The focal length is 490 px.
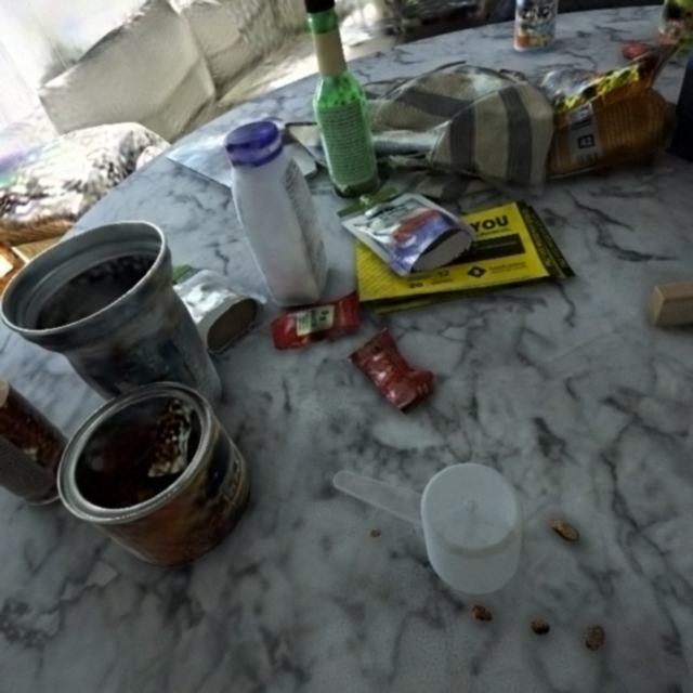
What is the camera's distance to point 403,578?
0.824 ft

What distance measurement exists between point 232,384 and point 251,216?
0.403ft

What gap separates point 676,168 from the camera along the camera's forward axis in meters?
0.439

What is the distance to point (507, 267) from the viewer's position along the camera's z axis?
0.386 metres

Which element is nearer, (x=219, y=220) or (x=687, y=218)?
(x=687, y=218)

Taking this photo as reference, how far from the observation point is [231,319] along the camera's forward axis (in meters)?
0.396

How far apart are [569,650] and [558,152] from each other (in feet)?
1.313

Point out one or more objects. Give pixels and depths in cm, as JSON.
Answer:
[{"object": "grey cup", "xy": [76, 304], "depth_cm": 31.5}, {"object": "green bottle", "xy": [352, 167], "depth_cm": 48.0}, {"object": "can", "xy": [108, 449], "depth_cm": 29.8}, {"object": "translucent plastic scoop", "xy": [481, 551], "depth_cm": 20.7}]

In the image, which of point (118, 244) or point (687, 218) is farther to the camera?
point (687, 218)

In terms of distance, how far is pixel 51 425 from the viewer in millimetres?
316

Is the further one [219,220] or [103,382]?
[219,220]

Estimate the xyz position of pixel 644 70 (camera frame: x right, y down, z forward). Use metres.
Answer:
(0.242, -0.224, 0.402)

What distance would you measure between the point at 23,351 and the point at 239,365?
0.220 meters

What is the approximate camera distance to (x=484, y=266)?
392 mm

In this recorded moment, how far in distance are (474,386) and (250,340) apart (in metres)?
0.179

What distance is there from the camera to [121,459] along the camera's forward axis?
308 millimetres

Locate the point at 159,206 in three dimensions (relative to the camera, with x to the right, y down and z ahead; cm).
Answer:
(-22.1, -16.6, 58.7)

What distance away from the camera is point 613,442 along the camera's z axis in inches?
10.96
